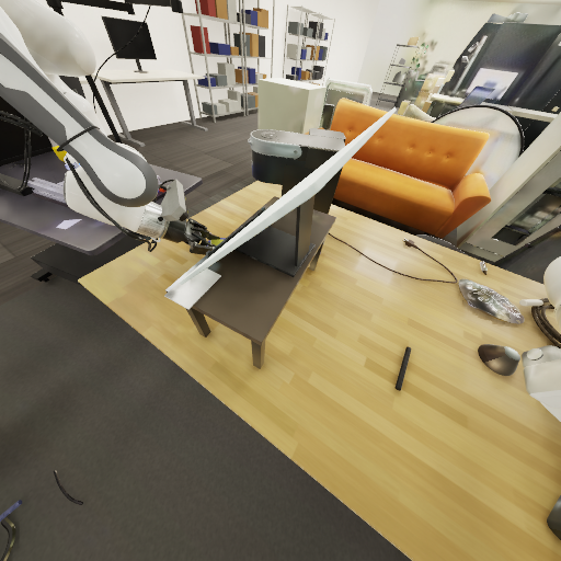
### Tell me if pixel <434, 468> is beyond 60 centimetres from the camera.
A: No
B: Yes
A

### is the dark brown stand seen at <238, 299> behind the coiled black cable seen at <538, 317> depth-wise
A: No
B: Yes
A

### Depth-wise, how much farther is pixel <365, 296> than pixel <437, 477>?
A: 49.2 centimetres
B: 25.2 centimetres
B

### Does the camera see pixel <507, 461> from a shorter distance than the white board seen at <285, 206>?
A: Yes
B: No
B

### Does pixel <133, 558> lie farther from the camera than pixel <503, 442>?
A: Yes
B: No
A

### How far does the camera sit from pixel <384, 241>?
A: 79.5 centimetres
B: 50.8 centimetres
A

